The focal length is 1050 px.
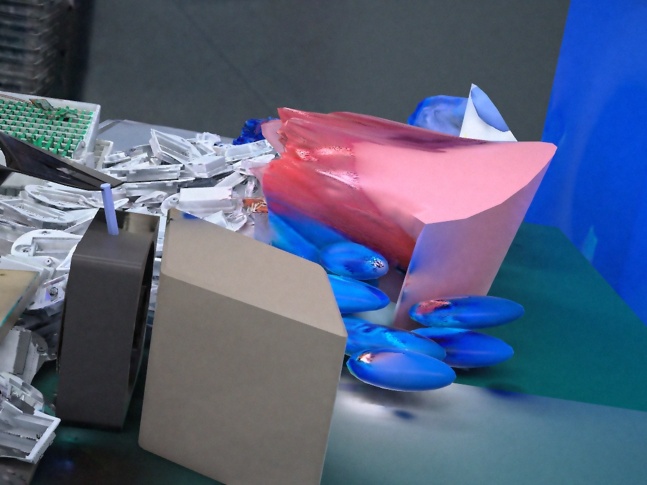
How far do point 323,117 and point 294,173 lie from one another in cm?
11.8

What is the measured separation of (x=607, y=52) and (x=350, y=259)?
31.40 inches

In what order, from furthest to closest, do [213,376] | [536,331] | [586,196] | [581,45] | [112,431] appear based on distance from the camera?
[581,45] > [586,196] > [536,331] > [112,431] > [213,376]

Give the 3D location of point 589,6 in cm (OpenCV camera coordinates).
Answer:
(44.2, -39.2, 174.2)

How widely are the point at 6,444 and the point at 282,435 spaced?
19.6 cm

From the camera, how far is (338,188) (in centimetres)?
101.9

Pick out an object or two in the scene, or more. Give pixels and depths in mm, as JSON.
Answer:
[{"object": "dark grey fan", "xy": [100, 347], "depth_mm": 772}, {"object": "loose white housing", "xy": [15, 209], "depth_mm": 1066}, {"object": "blue shell", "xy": [439, 314], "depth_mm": 1019}, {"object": "beige angular block", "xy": [206, 379], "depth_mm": 740}]

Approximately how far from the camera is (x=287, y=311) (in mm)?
703

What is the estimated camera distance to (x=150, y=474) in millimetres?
747

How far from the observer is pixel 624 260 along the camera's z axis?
4.731 ft

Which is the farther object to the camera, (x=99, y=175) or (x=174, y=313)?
(x=99, y=175)

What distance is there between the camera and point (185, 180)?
1.125 meters

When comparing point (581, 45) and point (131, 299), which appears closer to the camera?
point (131, 299)

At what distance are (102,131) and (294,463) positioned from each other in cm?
187.5

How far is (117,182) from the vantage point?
2.631 ft

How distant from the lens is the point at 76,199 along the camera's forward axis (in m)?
1.167

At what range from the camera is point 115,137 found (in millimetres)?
2368

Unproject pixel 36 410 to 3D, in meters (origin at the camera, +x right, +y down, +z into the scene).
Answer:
(-0.202, 0.118, 0.737)
